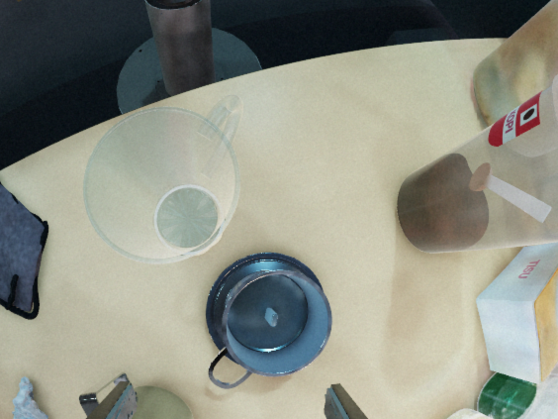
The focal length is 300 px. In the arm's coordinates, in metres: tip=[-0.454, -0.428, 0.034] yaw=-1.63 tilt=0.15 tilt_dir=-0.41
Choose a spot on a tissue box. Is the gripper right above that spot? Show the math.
Tissue box: pixel (511, 303)
Where the gripper would land: (226, 344)
Gap right in the picture ≈ 0.264 m
Gap up in the picture ≈ 0.006 m
Picture right, in the arm's axes = (cos(yaw), sin(yaw)) = (cos(-1.63), sin(-1.63)) = (-0.059, -0.998)
Picture up, in the arm's axes = (-sin(yaw), cos(yaw)) = (0.998, -0.059)
Move = gap right × picture right + gap up × picture up = 0.264 × (-0.059, -0.998) + 0.006 × (0.998, -0.059) = (-0.010, -0.264) m
Goal = tip + move = (-0.454, -0.428) + (-0.010, -0.264) = (-0.464, -0.692) m
Distance to move = √((-0.010)² + (-0.264)²) = 0.264 m
Lined up (within 0.02 m)? 0.264 ≥ 0.02, so no
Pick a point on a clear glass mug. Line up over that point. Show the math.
Clear glass mug: pixel (146, 183)
Where the gripper would land: (226, 344)
Gap right in the picture ≈ -0.053 m
Gap up in the picture ≈ 0.114 m
Picture right, in the arm's axes = (cos(yaw), sin(yaw)) = (cos(-1.63), sin(-1.63)) = (-0.059, -0.998)
Picture up, in the arm's axes = (-sin(yaw), cos(yaw)) = (0.998, -0.059)
Move = gap right × picture right + gap up × picture up = -0.053 × (-0.059, -0.998) + 0.114 × (0.998, -0.059) = (0.117, 0.046) m
Goal = tip + move = (-0.454, -0.428) + (0.117, 0.046) = (-0.337, -0.382) m
Distance to move = √(0.117² + 0.046²) = 0.126 m
Lined up already (within 0.02 m)? 0.126 ≥ 0.02, so no
